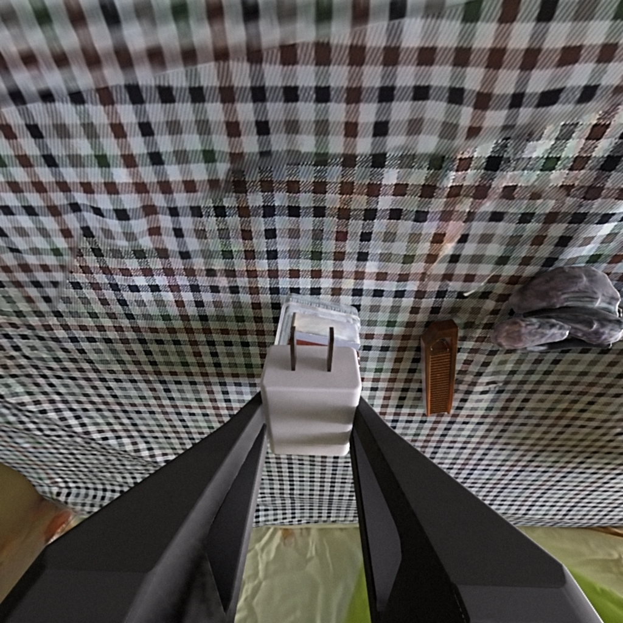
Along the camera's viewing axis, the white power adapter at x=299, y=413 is 0.091 metres out.
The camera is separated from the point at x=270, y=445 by 0.108 metres.
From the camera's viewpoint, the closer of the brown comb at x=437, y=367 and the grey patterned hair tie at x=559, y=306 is the grey patterned hair tie.
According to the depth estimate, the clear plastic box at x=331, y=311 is 0.164 metres from the camera.
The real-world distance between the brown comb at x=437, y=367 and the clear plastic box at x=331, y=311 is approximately 0.102 metres.
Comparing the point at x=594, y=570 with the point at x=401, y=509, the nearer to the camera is the point at x=401, y=509.
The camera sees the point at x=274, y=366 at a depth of 0.091 metres.
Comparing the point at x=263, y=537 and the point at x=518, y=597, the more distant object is the point at x=263, y=537.
